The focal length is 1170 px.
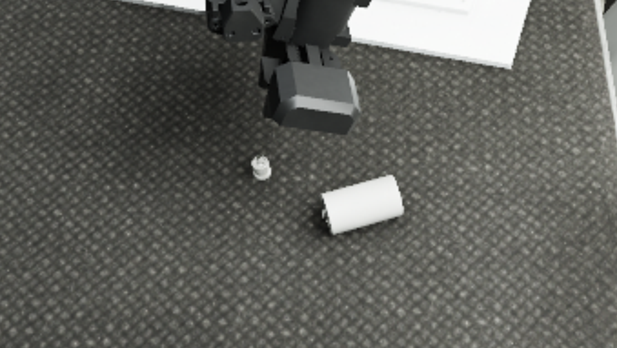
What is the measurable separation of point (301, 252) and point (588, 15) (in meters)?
0.35

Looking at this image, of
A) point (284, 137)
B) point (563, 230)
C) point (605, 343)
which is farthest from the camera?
point (284, 137)

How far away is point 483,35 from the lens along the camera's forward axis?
3.376 ft

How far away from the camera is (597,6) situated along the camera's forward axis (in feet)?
3.44

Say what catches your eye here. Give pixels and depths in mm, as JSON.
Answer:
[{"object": "thick cylinder", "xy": [379, 197], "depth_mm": 906}]

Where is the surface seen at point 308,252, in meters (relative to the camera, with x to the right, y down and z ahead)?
(0.000, 0.061, 0.920)

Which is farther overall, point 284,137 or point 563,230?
point 284,137

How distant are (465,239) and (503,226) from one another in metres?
0.03

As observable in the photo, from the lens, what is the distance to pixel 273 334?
2.887ft

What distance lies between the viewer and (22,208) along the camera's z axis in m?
0.97

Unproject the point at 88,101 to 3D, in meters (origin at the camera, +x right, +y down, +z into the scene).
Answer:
(-0.190, -0.064, 1.039)

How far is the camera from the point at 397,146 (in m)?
0.97

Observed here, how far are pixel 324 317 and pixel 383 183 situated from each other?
4.47 inches

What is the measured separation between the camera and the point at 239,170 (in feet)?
3.20

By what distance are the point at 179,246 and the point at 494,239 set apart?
247mm

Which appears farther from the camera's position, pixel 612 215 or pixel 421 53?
pixel 421 53

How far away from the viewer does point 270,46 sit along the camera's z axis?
3.036 feet

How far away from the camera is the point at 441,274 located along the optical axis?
89.4 centimetres
